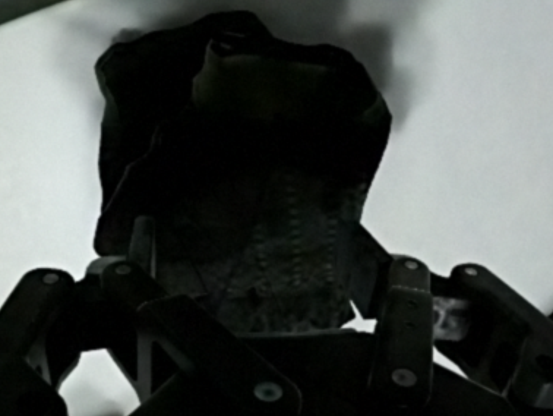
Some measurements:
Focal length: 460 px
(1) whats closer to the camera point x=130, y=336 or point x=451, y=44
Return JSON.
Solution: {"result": "point x=130, y=336"}
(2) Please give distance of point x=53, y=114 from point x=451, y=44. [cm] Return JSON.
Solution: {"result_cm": 22.1}
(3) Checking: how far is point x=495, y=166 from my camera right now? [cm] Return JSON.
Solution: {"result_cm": 27.3}
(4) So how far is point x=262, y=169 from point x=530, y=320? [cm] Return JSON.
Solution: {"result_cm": 11.9}
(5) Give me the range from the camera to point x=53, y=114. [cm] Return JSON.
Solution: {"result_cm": 20.4}
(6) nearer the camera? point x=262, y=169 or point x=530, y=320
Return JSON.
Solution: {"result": "point x=530, y=320"}
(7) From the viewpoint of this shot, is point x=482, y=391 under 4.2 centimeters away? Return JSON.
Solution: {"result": false}
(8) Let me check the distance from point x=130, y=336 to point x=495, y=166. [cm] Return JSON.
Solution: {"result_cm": 24.7}
